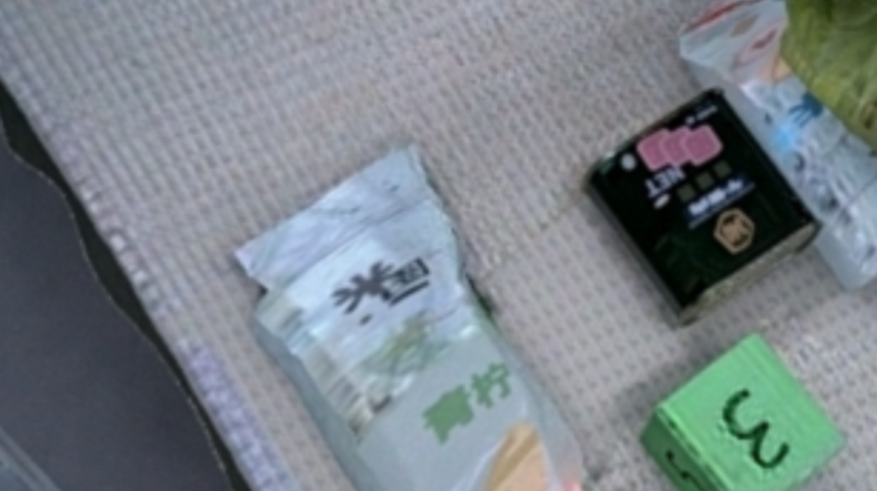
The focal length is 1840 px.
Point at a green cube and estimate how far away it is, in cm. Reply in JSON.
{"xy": [747, 458], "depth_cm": 89.5}
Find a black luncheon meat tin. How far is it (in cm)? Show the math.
Location: (744, 226)
Edges: (646, 128), (756, 281)
Span in the image = sqrt((756 - 646)**2 + (281 - 128)**2) = 188 px
Actual span ~ 10.1 cm
Distance = focal length * actual span / span in the image = 1840 * 10.1 / 188 = 98.9 cm
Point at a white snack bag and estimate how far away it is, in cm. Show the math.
Location: (341, 264)
Edges: (320, 434), (502, 331)
Span in the image = sqrt((502 - 320)**2 + (434 - 331)**2) = 209 px
Actual span ~ 11.0 cm
Distance = focal length * actual span / span in the image = 1840 * 11.0 / 209 = 96.8 cm
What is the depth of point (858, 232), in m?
0.96
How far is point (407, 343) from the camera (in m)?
0.94
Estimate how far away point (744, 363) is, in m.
0.91
